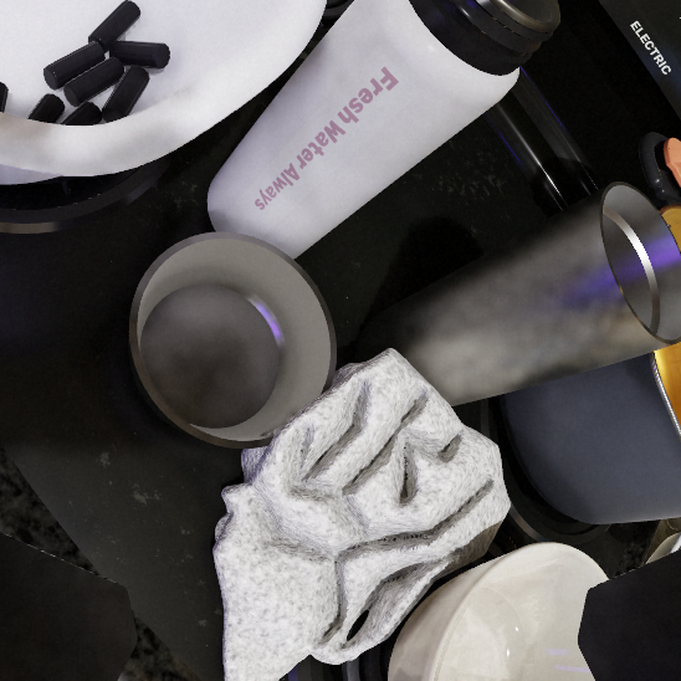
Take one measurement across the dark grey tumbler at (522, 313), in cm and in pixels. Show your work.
True size ≈ 7.1 cm
Edge pixels: (489, 252), (559, 378)
Apparent size = √((559 − 489)² + (378 − 252)²) = 144 px
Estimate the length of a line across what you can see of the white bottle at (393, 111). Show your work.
True size ≈ 6.8 cm
Edge pixels: (317, 45), (436, 149)
Apparent size = √((436 − 317)² + (149 − 45)²) = 158 px
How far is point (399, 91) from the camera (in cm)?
21.7
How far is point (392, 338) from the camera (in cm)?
33.4
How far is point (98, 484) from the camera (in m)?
0.257
